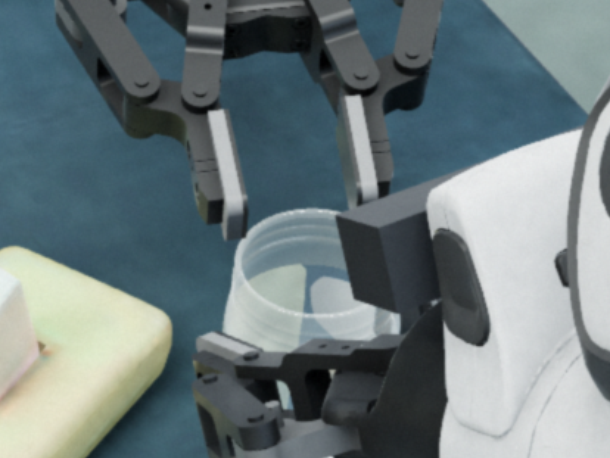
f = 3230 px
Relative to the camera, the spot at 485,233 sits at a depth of 861 millimeters.
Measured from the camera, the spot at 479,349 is 870 millimeters away.
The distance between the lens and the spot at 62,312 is 1133 millimeters.
